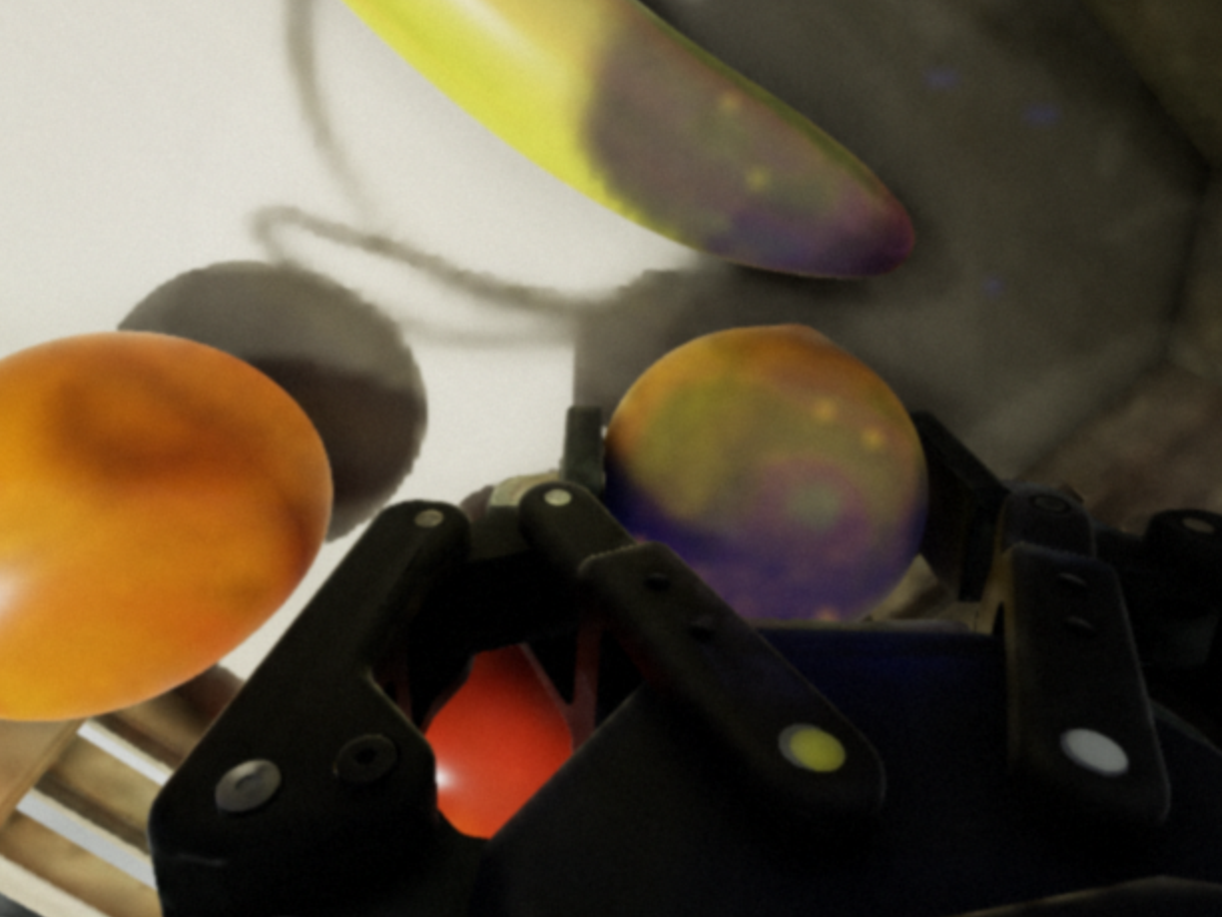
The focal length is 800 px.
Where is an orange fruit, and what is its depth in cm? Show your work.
Location: (154, 546)
Edges: (4, 357), (169, 689)
Span in pixels = sqrt((169 - 4)^2 + (689 - 357)^2) = 371 px
Physical span: about 6.4 cm
Depth = focal length * physical span / span in pixels = 800 * 6.4 / 371 = 13.8 cm
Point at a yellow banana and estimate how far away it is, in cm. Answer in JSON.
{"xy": [556, 42], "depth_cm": 12.4}
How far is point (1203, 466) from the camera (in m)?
0.15
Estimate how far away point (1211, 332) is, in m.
0.17
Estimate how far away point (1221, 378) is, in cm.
16.5
